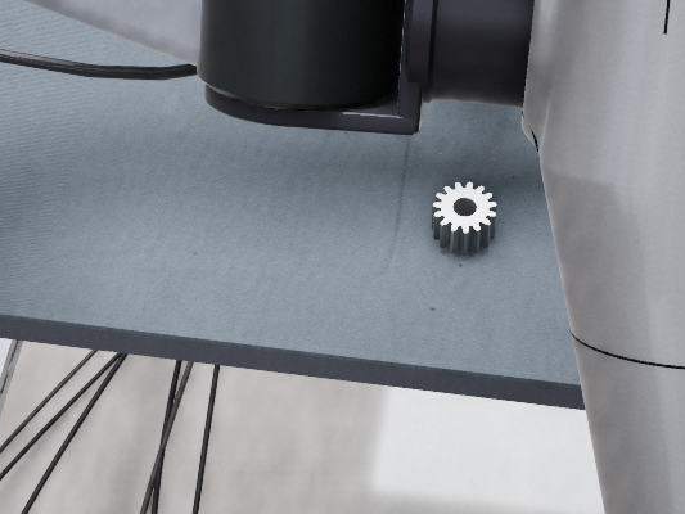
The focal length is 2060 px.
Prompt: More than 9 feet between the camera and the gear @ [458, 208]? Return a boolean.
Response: False

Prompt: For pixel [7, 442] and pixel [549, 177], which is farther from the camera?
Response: Pixel [7, 442].

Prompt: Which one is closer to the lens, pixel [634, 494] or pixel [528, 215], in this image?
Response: Pixel [634, 494].

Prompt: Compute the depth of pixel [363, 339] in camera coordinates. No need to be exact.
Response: About 4 feet.

